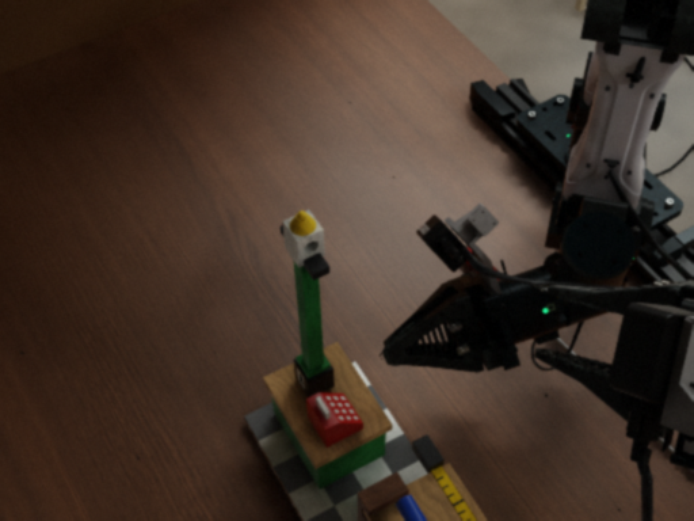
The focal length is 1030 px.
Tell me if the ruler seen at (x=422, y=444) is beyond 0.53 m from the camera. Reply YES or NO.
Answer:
YES
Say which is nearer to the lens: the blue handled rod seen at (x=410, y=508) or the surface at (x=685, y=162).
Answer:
blue handled rod seen at (x=410, y=508)
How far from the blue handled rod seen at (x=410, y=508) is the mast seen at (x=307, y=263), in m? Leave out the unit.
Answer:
0.195
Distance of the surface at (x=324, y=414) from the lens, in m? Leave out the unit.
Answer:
0.855
